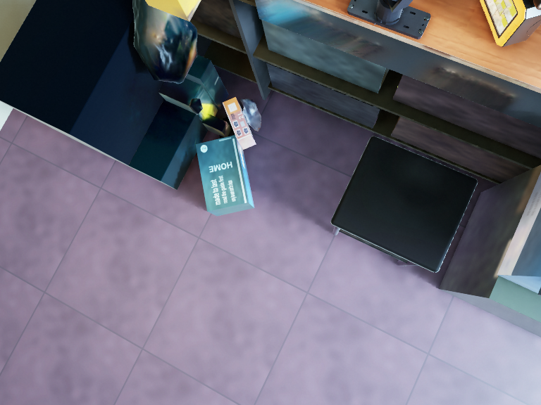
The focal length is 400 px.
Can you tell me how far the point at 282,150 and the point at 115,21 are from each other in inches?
36.42

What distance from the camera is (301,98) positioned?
6.535ft

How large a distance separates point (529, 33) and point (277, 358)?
1576 millimetres

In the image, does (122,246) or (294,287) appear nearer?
(294,287)

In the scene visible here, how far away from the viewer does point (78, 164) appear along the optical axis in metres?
2.16

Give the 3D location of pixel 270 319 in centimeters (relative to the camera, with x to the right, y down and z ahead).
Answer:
(-0.1, 55.7, 191.0)

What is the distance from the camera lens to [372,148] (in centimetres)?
140.4

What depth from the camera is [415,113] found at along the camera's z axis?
1.54 metres

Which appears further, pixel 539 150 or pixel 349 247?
pixel 349 247

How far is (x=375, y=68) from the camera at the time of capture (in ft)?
4.60

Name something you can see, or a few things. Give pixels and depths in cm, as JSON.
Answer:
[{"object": "stool", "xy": [414, 195], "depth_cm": 136.0}]

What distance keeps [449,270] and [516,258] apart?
2.023 ft

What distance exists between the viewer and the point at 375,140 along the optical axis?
140.7 centimetres

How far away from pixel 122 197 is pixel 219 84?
2.524 feet

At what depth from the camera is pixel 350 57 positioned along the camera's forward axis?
4.619 feet

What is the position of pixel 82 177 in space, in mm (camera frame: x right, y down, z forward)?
(-1000, -133, 2144)

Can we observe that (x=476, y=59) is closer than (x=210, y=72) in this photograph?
Yes

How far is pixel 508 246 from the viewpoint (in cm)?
132.6
